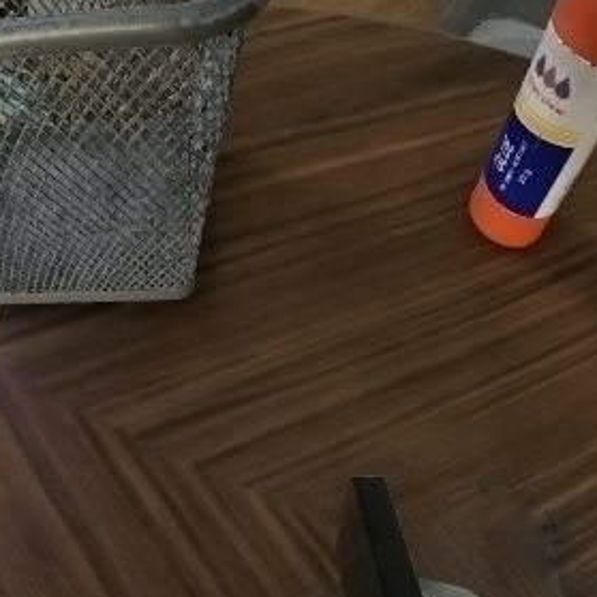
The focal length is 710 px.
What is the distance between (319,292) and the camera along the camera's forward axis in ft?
0.696

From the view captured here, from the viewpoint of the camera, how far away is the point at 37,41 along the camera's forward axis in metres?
0.102

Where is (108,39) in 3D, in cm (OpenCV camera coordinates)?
(-2.9, -4.2, 10.4)

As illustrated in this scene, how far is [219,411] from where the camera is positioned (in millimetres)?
189

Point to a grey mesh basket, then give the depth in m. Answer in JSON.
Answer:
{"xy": [125, 200], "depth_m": 0.153}

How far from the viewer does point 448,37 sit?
285 millimetres

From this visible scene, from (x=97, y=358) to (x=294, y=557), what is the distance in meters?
0.078

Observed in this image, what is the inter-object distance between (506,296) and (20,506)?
158 millimetres

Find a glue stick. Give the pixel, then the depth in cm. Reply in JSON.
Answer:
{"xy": [565, 90], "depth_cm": 17.3}

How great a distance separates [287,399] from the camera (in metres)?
0.193

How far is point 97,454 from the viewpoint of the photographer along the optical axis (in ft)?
0.586

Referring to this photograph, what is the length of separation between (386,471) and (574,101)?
111mm

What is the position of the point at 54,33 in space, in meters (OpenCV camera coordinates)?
(-0.037, -0.043, 0.101)

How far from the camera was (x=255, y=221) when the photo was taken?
0.732 ft

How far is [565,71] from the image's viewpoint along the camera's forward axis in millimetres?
169

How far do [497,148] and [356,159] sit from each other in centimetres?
5.2
